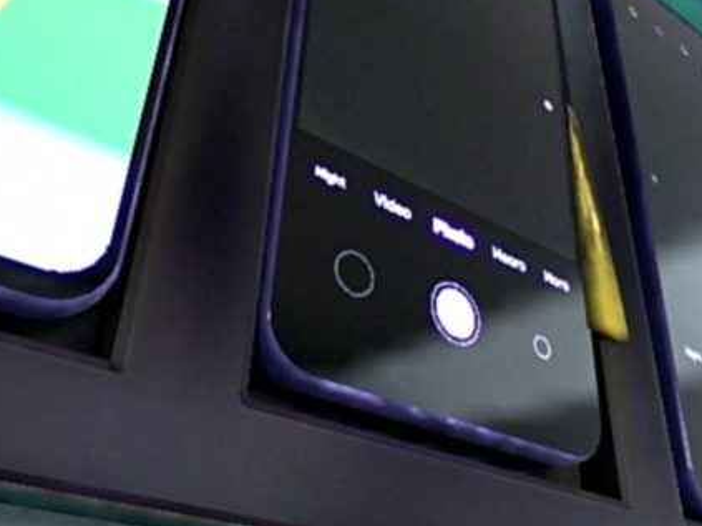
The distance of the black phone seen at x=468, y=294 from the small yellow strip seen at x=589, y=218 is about 4.9 centimetres.
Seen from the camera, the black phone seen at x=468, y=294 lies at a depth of 12.6 centimetres.
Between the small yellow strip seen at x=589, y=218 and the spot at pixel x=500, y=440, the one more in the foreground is the spot at pixel x=500, y=440.
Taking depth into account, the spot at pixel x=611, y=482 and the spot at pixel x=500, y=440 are 3.1 centimetres apart.
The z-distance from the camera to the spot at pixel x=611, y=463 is 13.6 centimetres.
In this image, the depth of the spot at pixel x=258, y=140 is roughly 11.0 centimetres.
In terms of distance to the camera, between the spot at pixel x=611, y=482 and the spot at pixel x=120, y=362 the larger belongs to the spot at pixel x=611, y=482.
